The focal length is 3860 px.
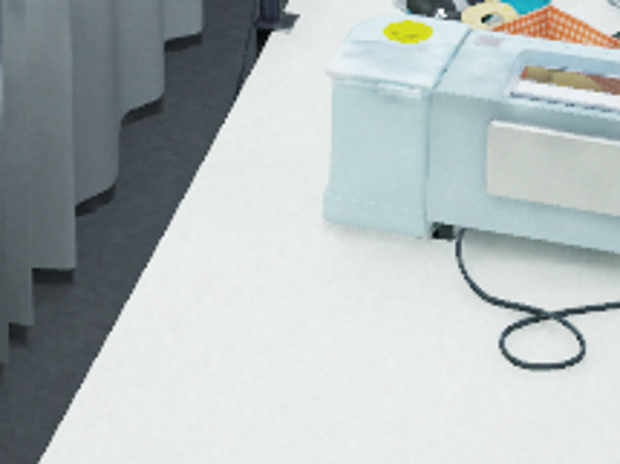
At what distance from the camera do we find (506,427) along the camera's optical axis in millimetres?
4189

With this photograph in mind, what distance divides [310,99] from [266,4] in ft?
0.694

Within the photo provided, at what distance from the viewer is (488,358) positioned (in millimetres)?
4313

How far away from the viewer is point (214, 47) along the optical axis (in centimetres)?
666.2

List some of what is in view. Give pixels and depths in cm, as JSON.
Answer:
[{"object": "light blue toaster oven", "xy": [598, 177], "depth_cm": 440.6}]

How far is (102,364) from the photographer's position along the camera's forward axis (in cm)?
428.3

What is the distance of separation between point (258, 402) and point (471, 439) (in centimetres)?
24.1

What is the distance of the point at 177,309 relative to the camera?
4.389 metres

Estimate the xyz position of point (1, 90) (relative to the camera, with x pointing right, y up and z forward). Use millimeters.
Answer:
(-433, 198, 5468)

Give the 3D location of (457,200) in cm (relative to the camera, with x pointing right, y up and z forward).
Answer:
(17.1, 3.7, 449.2)

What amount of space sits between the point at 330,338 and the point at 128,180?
1.943 m

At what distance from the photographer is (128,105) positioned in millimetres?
6381

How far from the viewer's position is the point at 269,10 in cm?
500.1

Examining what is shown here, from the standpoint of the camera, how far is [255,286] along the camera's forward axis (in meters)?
4.437
